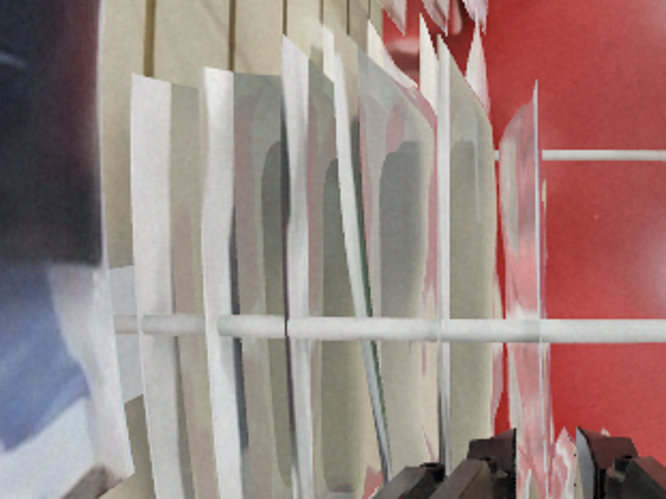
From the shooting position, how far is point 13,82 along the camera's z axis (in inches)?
4.52

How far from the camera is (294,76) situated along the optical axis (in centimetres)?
24.0

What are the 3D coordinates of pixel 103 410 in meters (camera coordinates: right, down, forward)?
(-0.049, 0.032, 0.145)

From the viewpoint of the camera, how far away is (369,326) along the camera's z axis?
0.742 feet

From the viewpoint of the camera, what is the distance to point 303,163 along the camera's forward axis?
0.25m

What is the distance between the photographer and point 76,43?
13.7 cm

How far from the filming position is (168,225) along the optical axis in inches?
10.41

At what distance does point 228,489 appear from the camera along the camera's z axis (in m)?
0.24

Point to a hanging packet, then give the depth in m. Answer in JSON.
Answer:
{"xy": [474, 253], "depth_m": 0.254}

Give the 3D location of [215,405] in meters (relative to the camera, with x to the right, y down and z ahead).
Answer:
(-0.040, 0.050, 0.235)

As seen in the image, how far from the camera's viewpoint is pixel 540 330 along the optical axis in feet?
0.70
